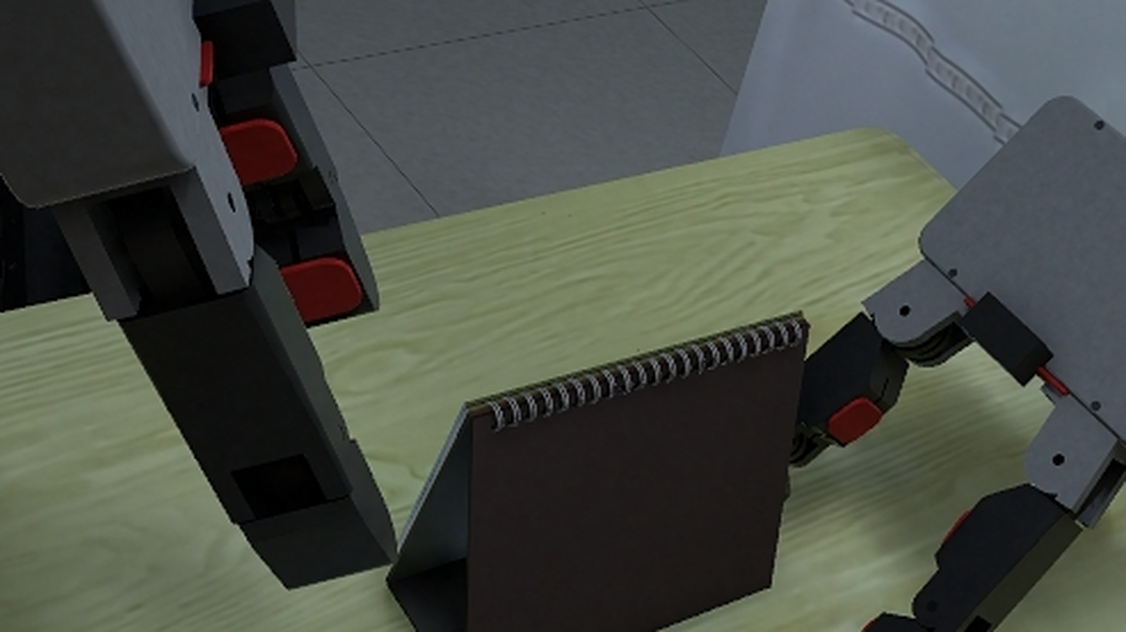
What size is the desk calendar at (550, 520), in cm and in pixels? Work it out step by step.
Real size ≈ 22.4 cm
Edges: (386, 584), (794, 426)
Size in pixels = √((794 − 386)² + (584 − 426)²) = 438 px
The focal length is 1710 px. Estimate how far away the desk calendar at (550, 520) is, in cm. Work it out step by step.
Distance from the camera = focal length × real size ÷ size in pixels = 1710 × 22.4 ÷ 438 = 87.5 cm
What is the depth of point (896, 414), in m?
1.070
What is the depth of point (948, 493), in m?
1.031
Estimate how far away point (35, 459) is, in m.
0.875
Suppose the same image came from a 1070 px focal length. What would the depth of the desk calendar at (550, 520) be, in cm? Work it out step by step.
Distance from the camera = focal length × real size ÷ size in pixels = 1070 × 22.4 ÷ 438 = 54.7 cm
